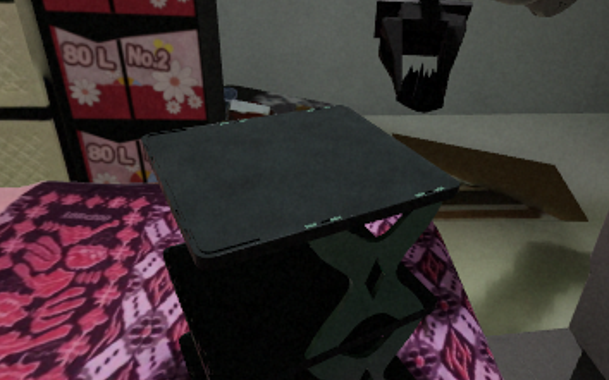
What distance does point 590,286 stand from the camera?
0.62 meters

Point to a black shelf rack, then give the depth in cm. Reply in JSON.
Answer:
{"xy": [258, 251], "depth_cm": 32.0}

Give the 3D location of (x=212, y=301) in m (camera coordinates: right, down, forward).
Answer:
(-0.085, 0.105, 0.461)

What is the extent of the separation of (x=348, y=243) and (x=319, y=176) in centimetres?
6.9

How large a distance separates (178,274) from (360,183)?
0.22 m

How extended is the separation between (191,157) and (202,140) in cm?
3.6

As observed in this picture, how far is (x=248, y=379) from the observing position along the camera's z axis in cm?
38.4

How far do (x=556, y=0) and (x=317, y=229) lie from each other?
74.0 cm

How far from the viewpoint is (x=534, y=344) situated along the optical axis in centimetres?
91.1

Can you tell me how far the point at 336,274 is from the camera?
19.33 inches

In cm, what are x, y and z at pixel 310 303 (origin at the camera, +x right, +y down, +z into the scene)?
(0.8, 10.9, 45.6)

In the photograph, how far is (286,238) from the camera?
12.79 inches

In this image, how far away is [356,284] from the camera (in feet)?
1.26

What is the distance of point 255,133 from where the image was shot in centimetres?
47.0

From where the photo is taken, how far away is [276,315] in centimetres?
44.4
